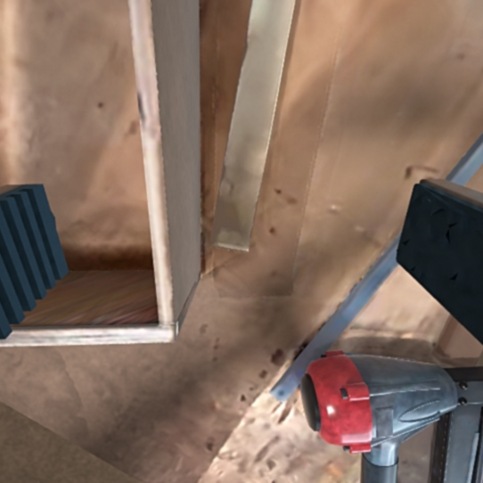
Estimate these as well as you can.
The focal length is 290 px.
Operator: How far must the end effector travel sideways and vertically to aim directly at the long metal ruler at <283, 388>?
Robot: Just 70 millimetres to the right and 343 millimetres down.
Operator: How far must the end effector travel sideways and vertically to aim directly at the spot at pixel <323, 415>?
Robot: Just 100 millimetres to the right and 295 millimetres down.
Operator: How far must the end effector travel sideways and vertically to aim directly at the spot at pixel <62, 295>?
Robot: Just 167 millimetres to the left and 146 millimetres down.
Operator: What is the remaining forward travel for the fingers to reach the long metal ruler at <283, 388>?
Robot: About 208 millimetres along the axis.
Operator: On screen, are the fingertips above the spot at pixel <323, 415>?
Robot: Yes.
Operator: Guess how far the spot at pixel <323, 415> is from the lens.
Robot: The spot at pixel <323, 415> sits about 325 millimetres away.
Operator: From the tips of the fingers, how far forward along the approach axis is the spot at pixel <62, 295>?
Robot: 172 millimetres along the approach axis.
